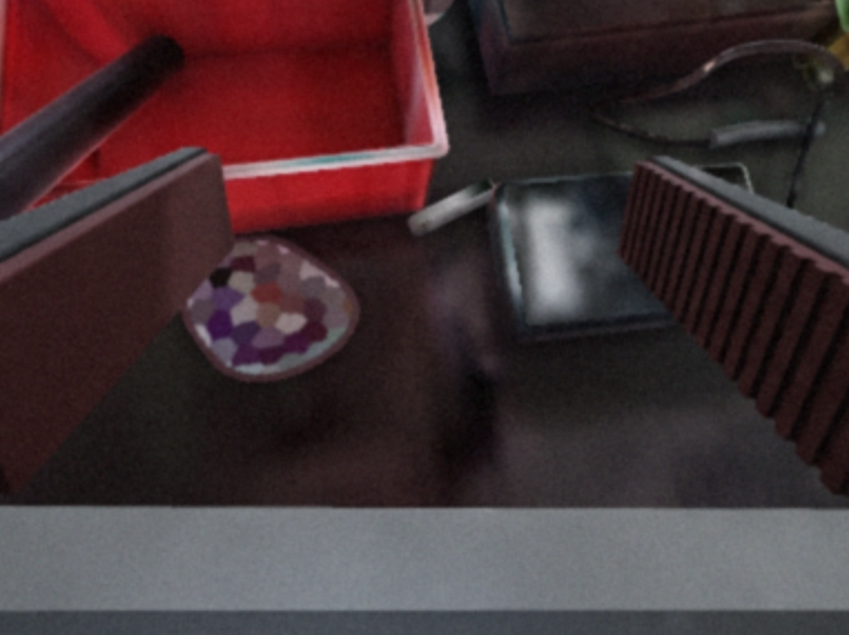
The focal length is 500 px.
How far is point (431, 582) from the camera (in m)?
0.02
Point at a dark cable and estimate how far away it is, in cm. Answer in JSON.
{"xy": [803, 128], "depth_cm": 22.9}
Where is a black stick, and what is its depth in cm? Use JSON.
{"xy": [96, 101], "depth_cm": 16.0}
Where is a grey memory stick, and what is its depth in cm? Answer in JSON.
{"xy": [455, 206], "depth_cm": 20.3}
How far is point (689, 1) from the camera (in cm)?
20.7
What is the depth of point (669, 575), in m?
0.02
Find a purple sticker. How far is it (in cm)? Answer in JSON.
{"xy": [286, 324], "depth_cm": 19.4}
